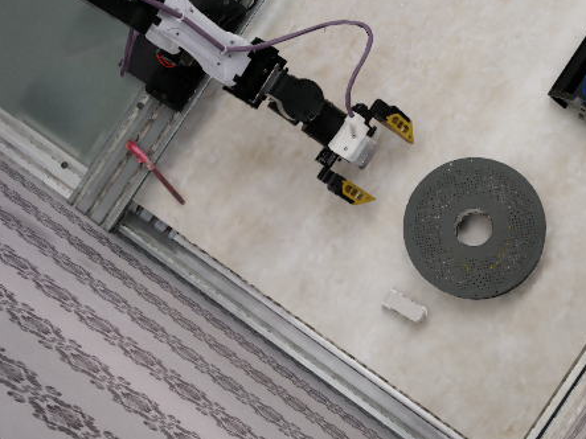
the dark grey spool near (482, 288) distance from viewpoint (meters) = 1.39
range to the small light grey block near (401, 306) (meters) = 1.38
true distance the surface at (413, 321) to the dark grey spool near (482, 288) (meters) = 0.11
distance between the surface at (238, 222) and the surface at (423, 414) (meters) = 0.40
